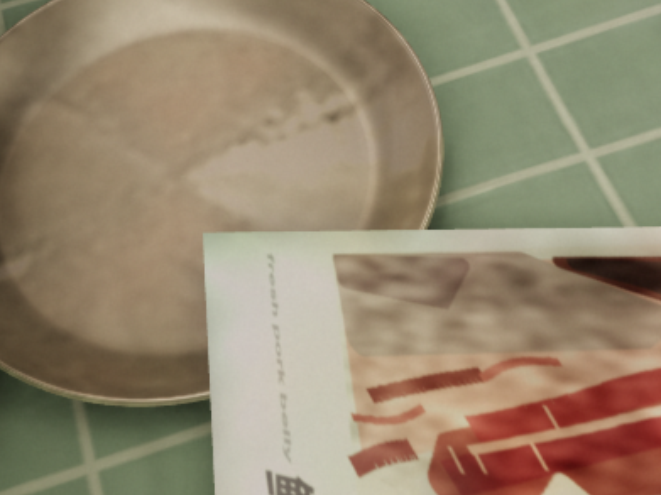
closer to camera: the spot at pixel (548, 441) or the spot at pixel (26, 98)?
the spot at pixel (548, 441)
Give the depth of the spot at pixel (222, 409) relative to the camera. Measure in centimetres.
25.3 cm
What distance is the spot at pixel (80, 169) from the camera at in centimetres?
30.7 cm
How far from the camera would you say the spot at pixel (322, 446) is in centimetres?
24.9 cm
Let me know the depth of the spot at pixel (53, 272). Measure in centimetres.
29.1 cm
